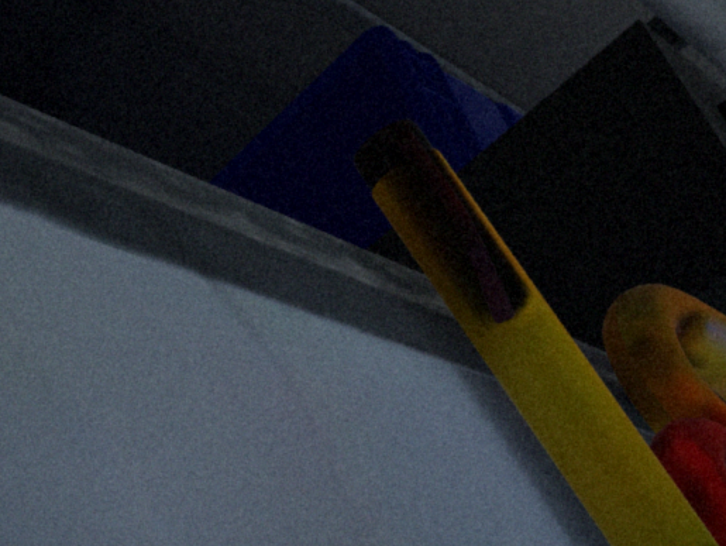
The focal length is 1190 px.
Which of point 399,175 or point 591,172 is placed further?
point 591,172

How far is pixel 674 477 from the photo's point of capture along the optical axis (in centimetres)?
21.4

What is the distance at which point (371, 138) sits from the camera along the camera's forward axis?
0.205 m

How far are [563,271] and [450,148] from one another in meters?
0.372

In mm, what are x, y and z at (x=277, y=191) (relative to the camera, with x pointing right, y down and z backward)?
(-82, -78, -1130)

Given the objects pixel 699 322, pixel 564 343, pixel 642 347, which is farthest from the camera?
pixel 699 322

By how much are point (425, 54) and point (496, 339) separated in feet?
2.905

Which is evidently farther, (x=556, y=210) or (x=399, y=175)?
(x=556, y=210)

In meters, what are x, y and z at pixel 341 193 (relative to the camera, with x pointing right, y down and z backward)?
(-0.021, -0.078, -1.168)

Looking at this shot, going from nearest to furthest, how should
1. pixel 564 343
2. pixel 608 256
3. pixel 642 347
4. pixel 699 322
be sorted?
1. pixel 564 343
2. pixel 642 347
3. pixel 699 322
4. pixel 608 256

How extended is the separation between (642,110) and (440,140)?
0.379 metres

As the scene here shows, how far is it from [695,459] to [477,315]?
0.169 feet

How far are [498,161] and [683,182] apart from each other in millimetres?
107

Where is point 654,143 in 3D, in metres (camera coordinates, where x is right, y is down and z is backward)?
(0.136, -0.060, -0.562)

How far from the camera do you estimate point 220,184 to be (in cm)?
110.3

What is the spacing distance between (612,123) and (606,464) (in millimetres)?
413

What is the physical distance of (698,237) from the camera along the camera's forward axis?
1.753 feet

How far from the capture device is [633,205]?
56.1 cm

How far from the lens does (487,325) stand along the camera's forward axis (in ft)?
0.645

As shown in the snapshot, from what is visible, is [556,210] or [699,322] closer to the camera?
[699,322]

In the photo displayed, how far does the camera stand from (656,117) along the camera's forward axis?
566mm

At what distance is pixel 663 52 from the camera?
0.576 m

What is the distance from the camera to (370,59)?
1.029 m
